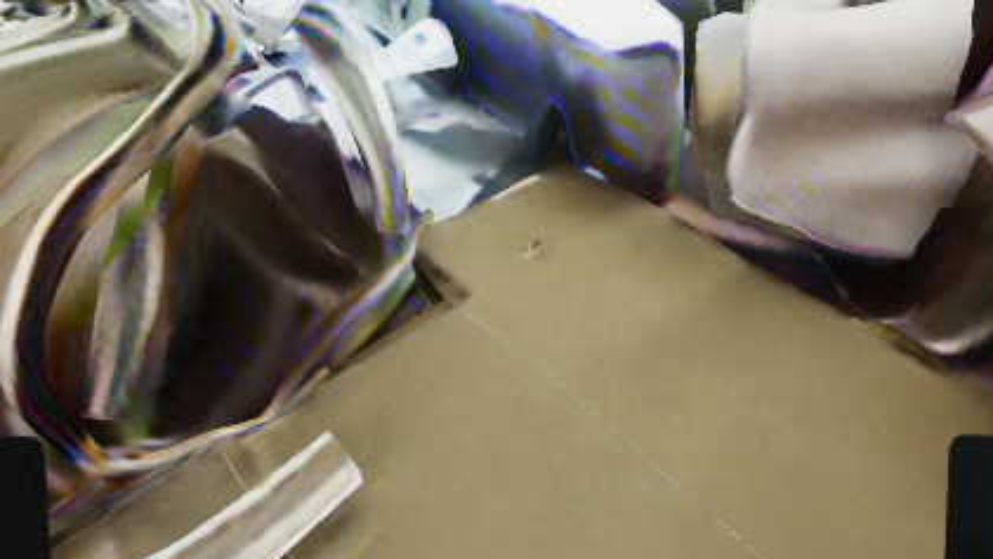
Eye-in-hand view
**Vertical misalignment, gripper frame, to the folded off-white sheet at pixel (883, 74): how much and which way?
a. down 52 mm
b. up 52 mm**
b.

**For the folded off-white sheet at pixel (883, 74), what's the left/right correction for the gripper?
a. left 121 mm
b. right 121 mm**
b.

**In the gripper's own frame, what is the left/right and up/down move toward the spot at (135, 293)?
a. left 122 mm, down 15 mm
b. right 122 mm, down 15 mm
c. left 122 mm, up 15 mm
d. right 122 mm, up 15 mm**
a.

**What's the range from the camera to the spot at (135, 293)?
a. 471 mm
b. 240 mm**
b.

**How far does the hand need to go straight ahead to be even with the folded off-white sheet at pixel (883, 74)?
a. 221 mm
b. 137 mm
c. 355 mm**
a.

